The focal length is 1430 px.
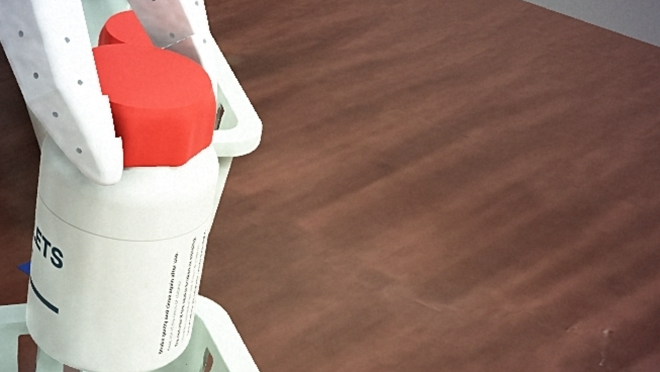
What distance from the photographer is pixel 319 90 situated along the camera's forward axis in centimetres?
70.2

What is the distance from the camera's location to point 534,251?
0.606 meters

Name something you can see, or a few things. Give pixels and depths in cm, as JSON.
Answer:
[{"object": "red capped pill bottle", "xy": [107, 322], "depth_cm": 35.9}]

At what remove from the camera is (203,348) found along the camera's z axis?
43.0cm

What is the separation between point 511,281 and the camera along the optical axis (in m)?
0.582

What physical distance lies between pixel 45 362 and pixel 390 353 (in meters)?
0.148

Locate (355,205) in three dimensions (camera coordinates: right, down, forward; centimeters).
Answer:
(1.1, 0.8, 61.3)

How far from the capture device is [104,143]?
1.075 feet

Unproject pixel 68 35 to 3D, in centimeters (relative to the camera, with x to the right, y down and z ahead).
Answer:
(-5.9, -3.4, 32.4)

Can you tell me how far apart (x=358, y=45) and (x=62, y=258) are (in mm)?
419

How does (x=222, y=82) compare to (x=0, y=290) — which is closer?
(x=0, y=290)

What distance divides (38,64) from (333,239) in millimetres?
278

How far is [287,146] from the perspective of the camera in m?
0.648

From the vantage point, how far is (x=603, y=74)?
0.776m

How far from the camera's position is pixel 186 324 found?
37.6 centimetres

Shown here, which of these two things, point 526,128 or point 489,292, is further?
point 526,128

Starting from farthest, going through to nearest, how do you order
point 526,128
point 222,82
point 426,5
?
point 426,5 > point 526,128 > point 222,82

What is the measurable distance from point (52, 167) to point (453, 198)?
31.1cm
